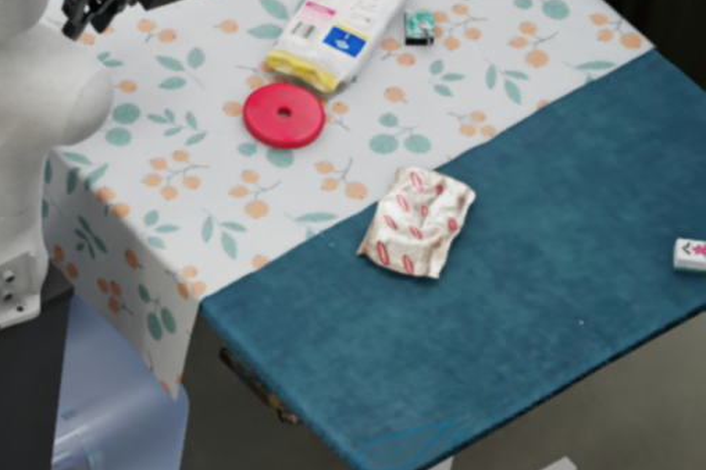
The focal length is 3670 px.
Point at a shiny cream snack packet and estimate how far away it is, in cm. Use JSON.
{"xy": [423, 227], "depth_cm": 420.5}
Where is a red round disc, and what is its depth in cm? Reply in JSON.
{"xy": [303, 110], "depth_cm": 434.3}
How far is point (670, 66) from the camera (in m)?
4.447
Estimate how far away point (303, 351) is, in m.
4.116
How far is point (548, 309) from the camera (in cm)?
417.8
